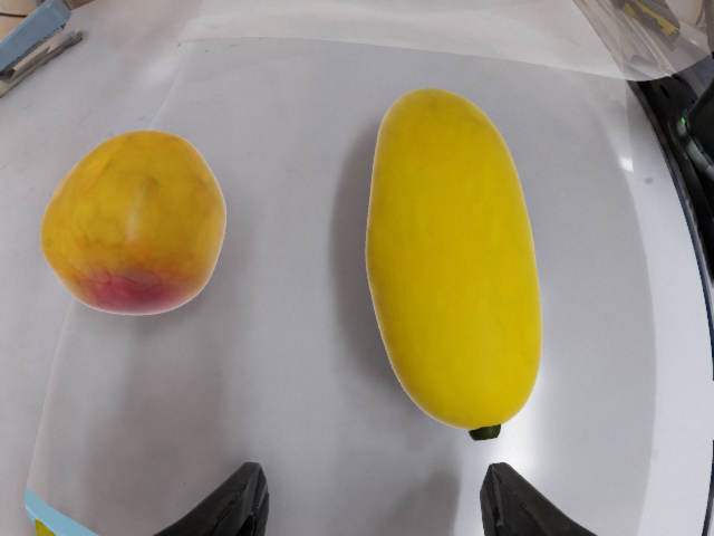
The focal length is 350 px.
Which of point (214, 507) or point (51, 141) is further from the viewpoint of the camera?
point (51, 141)

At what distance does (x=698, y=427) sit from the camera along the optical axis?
98 millimetres

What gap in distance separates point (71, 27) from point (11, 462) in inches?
17.72

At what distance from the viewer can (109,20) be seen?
24.0 centimetres

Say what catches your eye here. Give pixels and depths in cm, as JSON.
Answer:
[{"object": "yellow elongated produce", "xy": [468, 265], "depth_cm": 8.3}]

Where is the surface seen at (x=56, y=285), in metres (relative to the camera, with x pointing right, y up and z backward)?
(-0.150, -0.009, -0.131)

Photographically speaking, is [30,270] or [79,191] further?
[30,270]

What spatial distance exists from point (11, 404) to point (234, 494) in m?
0.152

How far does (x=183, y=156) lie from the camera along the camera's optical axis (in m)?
0.093

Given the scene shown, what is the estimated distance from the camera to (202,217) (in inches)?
3.78

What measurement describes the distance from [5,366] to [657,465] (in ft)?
1.037

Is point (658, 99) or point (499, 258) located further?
point (658, 99)

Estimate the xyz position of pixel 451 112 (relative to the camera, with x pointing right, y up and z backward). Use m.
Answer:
(0.032, 0.052, -0.108)

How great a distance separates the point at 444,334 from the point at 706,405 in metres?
0.160

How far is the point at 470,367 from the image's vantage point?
7.5 cm

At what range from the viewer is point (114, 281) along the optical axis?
0.081m

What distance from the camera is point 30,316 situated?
0.125 metres

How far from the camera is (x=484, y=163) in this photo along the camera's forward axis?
0.319ft
